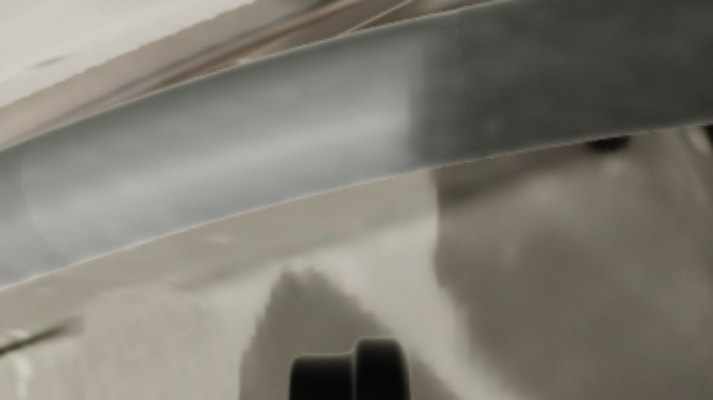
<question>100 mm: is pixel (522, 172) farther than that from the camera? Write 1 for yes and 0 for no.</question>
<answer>1</answer>
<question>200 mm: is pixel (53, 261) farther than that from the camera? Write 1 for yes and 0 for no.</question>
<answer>0</answer>
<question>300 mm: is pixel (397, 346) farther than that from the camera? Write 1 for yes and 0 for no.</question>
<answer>0</answer>
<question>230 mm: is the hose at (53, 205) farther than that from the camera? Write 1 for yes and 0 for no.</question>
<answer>0</answer>
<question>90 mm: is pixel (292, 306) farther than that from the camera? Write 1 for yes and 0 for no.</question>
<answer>1</answer>
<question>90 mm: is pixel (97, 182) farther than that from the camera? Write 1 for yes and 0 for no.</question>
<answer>1</answer>
